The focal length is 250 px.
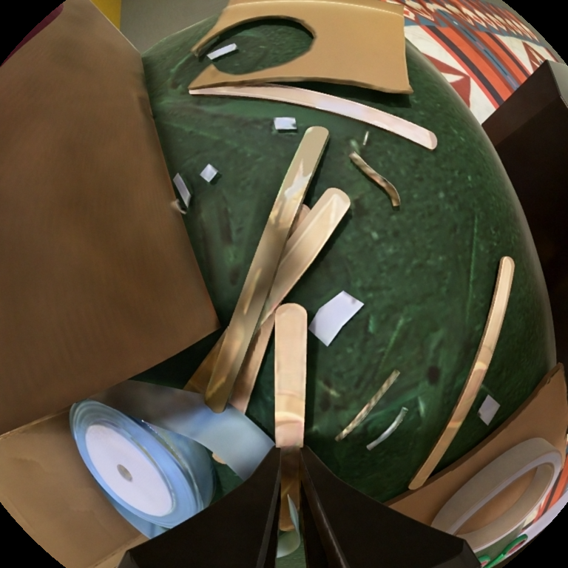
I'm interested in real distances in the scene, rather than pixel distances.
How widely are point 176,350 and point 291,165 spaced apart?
7.6 cm

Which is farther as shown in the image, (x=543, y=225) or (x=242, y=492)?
(x=543, y=225)

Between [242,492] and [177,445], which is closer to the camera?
[242,492]

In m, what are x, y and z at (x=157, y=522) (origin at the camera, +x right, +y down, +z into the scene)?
(-0.073, 0.136, 0.080)

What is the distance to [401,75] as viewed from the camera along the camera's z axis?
0.239 ft

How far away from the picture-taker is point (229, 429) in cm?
8.5

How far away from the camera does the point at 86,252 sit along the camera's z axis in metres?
0.041

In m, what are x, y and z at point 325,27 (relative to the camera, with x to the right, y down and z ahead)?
(0.022, -0.132, 0.076)

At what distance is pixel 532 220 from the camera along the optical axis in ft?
0.753

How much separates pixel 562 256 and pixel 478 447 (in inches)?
13.43

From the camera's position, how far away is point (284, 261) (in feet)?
0.284

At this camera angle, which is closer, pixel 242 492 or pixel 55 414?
pixel 242 492

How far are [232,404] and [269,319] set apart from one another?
40mm

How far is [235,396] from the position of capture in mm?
92

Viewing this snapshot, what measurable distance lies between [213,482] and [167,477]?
0.084ft

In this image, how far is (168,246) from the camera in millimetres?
79

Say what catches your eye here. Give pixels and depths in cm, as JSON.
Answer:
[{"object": "cardboard offcut", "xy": [372, 51], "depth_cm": 7.4}, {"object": "wooden craft stick", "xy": [231, 345], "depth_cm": 8.7}, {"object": "brown cardboard square", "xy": [427, 502], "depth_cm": 7.9}, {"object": "white tape roll", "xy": [460, 500], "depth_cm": 6.9}]

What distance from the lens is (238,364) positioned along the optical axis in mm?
85
